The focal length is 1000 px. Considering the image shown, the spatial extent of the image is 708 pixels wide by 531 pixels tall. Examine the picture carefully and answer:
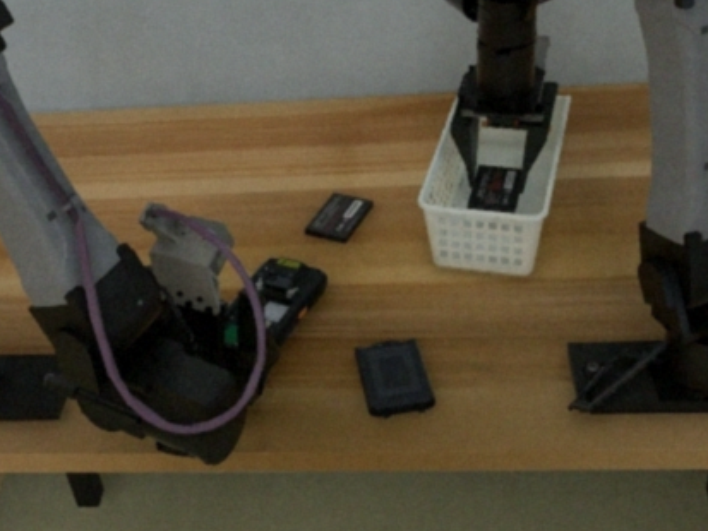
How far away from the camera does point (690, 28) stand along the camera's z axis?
706mm

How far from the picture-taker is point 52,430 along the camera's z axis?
887 mm

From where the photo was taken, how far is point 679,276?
796mm

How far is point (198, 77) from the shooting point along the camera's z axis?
130.0 centimetres

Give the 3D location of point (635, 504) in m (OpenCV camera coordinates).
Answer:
(0.458, 0.390, 1.690)

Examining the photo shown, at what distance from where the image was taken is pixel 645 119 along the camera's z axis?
1.218 meters

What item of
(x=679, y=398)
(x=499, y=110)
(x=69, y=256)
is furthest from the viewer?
(x=499, y=110)

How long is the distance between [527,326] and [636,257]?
0.152 metres

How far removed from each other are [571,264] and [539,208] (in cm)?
9.8

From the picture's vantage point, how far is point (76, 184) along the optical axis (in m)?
1.197

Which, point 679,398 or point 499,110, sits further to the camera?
point 499,110

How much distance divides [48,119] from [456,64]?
0.550 metres

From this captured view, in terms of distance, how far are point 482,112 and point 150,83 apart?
1.672ft

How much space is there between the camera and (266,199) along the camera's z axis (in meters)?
1.143

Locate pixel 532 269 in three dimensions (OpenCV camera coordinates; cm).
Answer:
(17.5, 0.4, 100.2)

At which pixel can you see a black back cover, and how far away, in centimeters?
(386, 370), 90.5 centimeters

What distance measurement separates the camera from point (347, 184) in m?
1.156

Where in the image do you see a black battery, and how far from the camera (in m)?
[348, 209], 1.102 m
